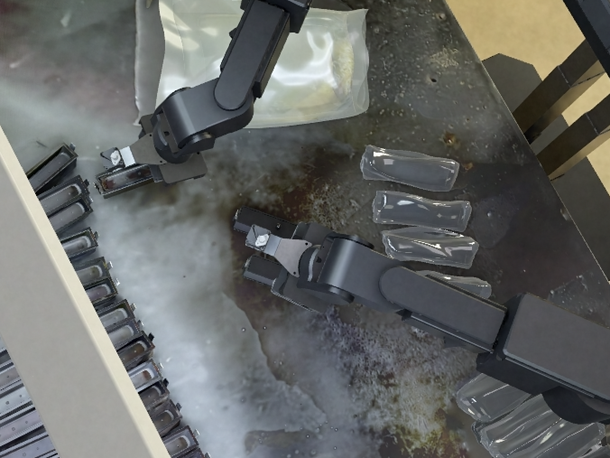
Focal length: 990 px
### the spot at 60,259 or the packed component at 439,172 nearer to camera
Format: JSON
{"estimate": "spot at 60,259"}

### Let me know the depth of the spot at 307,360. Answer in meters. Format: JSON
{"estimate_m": 1.44}

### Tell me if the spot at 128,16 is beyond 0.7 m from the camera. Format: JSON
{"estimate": true}

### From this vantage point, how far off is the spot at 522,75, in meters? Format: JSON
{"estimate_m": 2.45}

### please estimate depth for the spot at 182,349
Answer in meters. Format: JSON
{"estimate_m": 1.41}

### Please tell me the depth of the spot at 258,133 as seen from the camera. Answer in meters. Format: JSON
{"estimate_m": 1.51}

